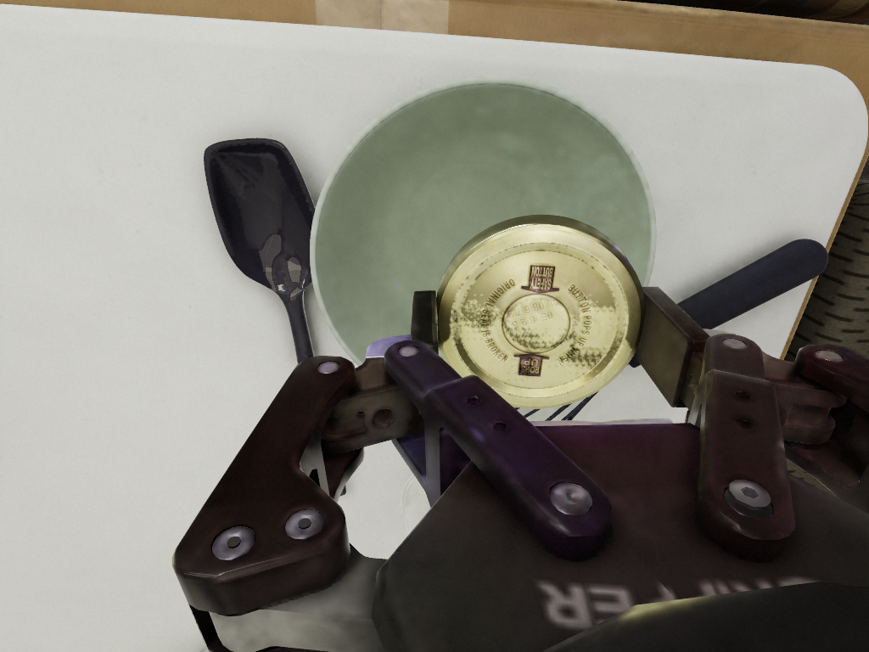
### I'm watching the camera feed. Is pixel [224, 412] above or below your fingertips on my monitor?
In the camera image, pixel [224, 412] is below the fingertips.

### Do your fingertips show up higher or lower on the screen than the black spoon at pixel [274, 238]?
In the 2D image, the fingertips appear lower than the black spoon at pixel [274, 238].

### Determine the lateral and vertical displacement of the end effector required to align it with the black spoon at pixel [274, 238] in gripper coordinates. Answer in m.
The alignment correction needed for the black spoon at pixel [274, 238] in the gripper's own frame is 0.122 m to the left and 0.011 m down.

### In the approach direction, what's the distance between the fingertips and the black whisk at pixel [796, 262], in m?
About 0.104 m.

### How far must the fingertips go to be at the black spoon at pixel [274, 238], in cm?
The black spoon at pixel [274, 238] is 16.8 cm away.

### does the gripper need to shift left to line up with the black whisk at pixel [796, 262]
no

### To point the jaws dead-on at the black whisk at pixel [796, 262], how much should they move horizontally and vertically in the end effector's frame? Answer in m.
To line the gripper up with the black whisk at pixel [796, 262] in its own frame, it should move 0.168 m to the right and 0.022 m down.

